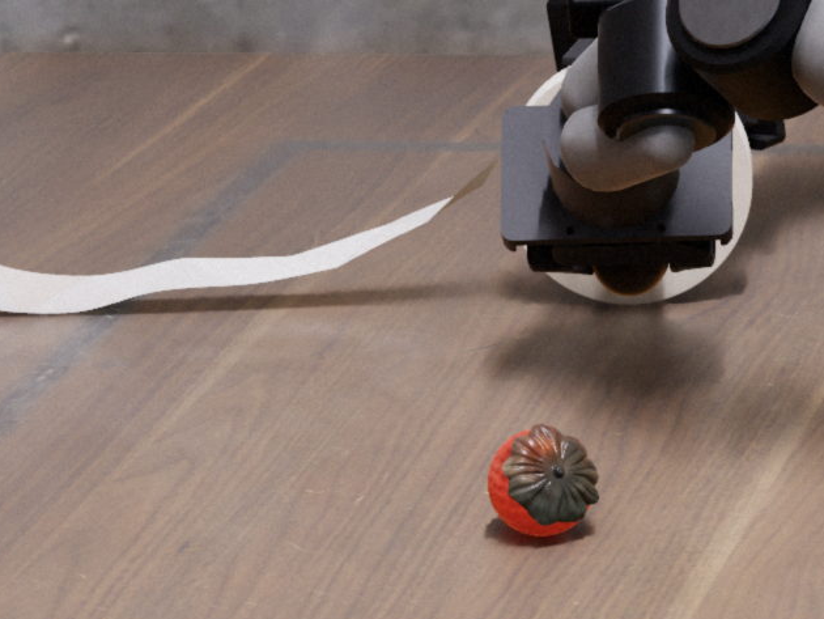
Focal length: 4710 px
[request] Would the red strawberry at (548, 488) go between two walls 0.03 m apart? Write 1 for yes and 0 for no.
[reply] 0
[request] Looking at this photo, what's the depth of the red strawberry at (548, 488)?
[reply] 1.88 m
